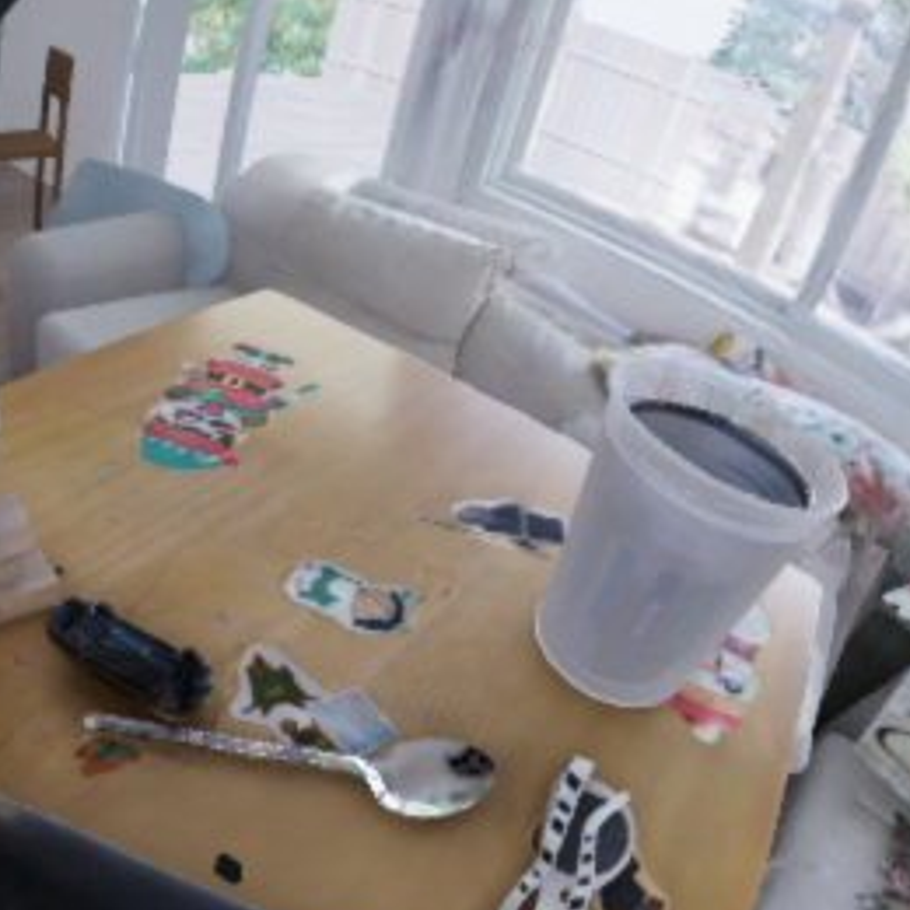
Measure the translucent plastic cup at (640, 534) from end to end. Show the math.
Real span ≈ 16.6 cm
Edge pixels: (540, 646), (763, 399)
Span in pixels = √((763 - 540)² + (646 - 399)²) = 333 px
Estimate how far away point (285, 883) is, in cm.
25.6
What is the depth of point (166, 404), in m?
0.46
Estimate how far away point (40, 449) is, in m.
0.40
